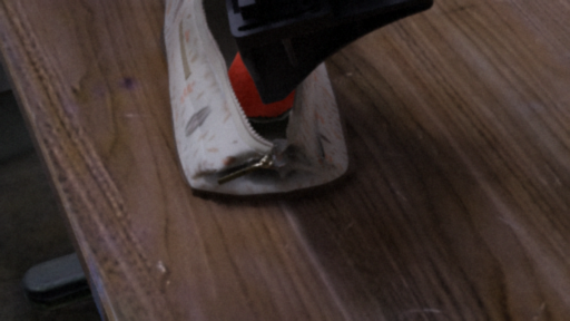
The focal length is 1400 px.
**Estimate the distance between the camera and the spot at pixel (x=315, y=168).
A: 178.7 centimeters
B: 116.5 centimeters
C: 274.1 centimeters
D: 75.9 centimeters**
D

**Say which is more distant from the camera: the spot at pixel (x=56, y=298) or the spot at pixel (x=527, y=181).
A: the spot at pixel (x=527, y=181)
B: the spot at pixel (x=56, y=298)**
B

**Determine whether the spot at pixel (x=355, y=200) is positioned at a distance of less than 100 centimeters from the camera.
A: Yes
B: No**
A

**Camera-to-spot at pixel (x=356, y=274) range?
A: 20.9 centimeters
B: 71.9 centimeters
C: 38.8 centimeters
D: 11.3 centimeters**
B

